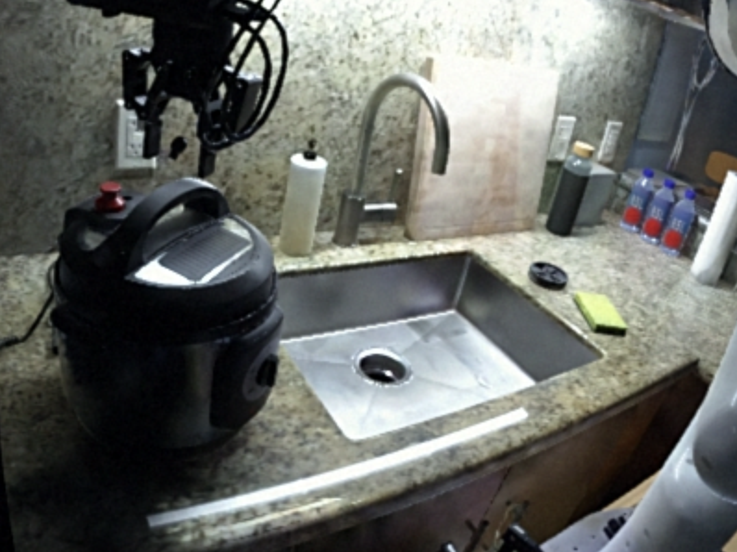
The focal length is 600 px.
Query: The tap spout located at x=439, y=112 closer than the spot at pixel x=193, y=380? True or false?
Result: false
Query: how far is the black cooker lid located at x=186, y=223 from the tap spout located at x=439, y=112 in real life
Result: 18.3 inches
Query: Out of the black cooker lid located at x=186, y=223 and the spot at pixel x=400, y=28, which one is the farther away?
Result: the spot at pixel x=400, y=28
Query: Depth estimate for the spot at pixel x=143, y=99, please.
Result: 20.9 inches
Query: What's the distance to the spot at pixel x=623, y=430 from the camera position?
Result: 42.4 inches
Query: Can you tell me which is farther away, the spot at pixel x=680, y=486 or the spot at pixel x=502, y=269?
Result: the spot at pixel x=502, y=269
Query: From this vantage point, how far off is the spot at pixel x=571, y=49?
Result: 51.2 inches
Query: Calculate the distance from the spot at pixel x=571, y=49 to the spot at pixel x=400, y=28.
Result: 19.7 inches
